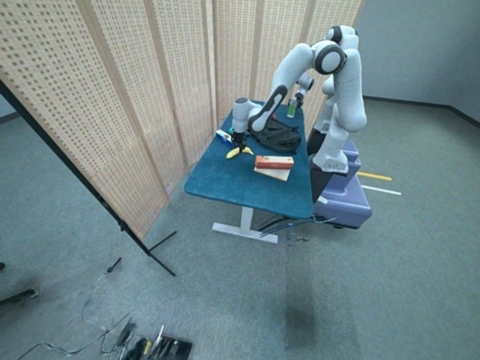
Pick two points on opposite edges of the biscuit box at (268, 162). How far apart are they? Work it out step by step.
Real size ≈ 23.1 cm
Endpoints: (255, 162), (293, 163)
Size in the image = √((293 − 255)² + (163 − 162)²) = 38 px
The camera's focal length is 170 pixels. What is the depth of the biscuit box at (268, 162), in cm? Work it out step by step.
Distance from the camera = focal length × real size / size in the image = 170 × 23.1 / 38 = 103.3 cm
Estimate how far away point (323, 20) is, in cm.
159.6
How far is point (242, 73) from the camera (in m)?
2.028
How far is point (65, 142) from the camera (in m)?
0.722
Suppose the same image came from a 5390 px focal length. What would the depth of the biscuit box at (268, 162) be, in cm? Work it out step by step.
Distance from the camera = focal length × real size / size in the image = 5390 × 23.1 / 38 = 3276.6 cm
